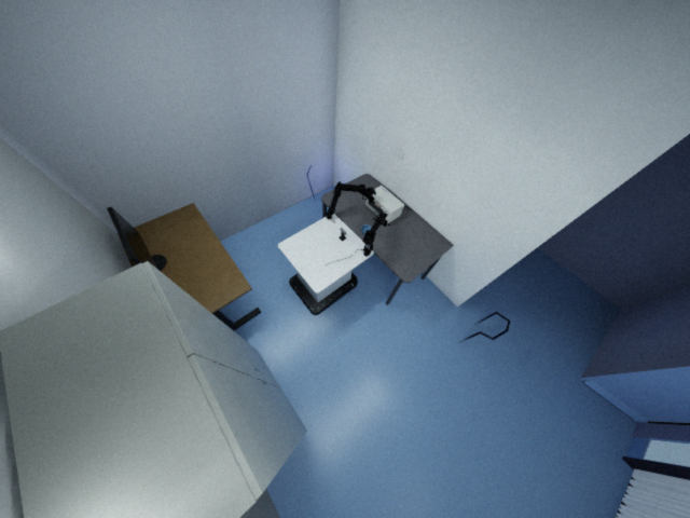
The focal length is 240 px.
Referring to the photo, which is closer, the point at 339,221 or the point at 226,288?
the point at 226,288

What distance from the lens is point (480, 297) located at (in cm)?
309.0

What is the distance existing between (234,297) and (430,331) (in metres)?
2.160

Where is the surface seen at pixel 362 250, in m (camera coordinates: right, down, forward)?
(0.179, -0.081, 2.407)

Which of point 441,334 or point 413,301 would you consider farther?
point 413,301

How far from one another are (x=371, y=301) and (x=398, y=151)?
1.720 metres

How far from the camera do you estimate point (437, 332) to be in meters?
2.809

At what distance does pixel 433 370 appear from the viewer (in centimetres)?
259.1

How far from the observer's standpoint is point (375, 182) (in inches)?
116.46

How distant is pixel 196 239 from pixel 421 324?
2.615 m

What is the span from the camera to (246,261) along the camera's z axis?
10.246ft

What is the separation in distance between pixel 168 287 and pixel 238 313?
190.8 centimetres

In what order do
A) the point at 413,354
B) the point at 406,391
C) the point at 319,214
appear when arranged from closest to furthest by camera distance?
the point at 406,391 → the point at 413,354 → the point at 319,214

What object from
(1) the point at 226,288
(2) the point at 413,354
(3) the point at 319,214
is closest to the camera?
(1) the point at 226,288

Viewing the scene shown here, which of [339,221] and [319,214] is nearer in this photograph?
[339,221]

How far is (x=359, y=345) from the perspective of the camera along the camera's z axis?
2.672 metres

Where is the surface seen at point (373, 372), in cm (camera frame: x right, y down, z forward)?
(30.2, 120.4, 253.8)

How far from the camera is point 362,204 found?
2.753 metres

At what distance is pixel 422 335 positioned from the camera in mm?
2783

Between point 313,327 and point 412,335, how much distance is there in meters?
1.148

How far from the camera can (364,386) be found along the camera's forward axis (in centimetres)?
246.4

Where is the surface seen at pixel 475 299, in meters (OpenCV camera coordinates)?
(1.677, 0.518, 3.070)

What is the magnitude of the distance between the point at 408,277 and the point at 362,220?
0.798 metres
